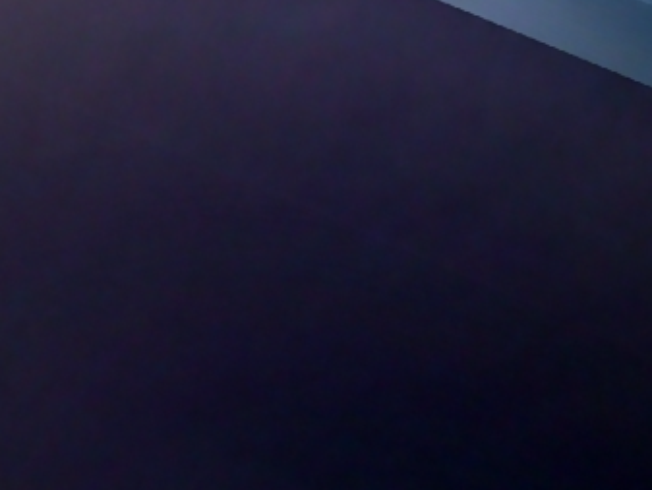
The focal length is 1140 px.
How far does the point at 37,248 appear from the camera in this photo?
99.2 cm

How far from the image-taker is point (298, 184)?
1036 mm

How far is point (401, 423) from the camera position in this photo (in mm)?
971

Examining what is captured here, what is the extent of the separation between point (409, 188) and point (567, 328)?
0.613ft

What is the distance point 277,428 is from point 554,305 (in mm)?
269

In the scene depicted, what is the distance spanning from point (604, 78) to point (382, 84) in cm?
21.4

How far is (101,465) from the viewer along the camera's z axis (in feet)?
3.066

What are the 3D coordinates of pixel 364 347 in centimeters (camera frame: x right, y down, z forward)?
(3.3, 8.8, 99.0)

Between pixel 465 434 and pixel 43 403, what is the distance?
1.166 ft

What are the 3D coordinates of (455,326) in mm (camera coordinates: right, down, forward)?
(113, 71, 1005)

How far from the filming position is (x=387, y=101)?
107.4cm

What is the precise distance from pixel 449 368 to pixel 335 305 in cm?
11.2

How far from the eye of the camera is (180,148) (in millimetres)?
1038

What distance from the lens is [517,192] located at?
105.4 centimetres

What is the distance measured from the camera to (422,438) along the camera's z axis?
38.11 inches

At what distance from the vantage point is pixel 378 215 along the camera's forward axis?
1033 mm

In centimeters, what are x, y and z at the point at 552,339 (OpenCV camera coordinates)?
(19.7, 8.3, 100.9)
